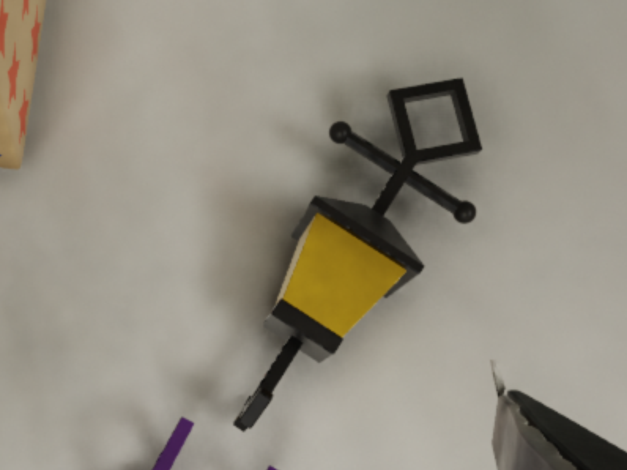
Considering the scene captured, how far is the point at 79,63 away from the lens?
0.707 ft

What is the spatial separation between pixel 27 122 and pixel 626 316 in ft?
0.472

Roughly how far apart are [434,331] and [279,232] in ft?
0.136

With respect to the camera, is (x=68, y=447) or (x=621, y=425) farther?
(x=621, y=425)

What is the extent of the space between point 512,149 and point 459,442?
0.234 feet

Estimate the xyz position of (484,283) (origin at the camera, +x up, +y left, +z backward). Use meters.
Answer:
(-0.011, -0.039, -0.220)

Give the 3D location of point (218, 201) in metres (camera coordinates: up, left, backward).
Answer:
(0.008, 0.022, -0.213)

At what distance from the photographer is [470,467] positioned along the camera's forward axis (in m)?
0.207

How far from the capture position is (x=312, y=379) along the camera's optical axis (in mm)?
205

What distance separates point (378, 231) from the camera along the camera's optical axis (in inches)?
7.55

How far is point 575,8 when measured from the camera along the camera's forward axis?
0.803 ft

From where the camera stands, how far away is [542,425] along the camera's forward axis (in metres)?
0.113

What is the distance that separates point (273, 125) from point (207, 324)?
5.0 centimetres

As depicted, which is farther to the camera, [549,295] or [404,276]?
[549,295]

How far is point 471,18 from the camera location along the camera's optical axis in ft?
0.782

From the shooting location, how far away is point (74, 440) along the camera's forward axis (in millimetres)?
192

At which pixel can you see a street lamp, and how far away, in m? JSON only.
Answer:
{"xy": [359, 253], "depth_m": 0.190}
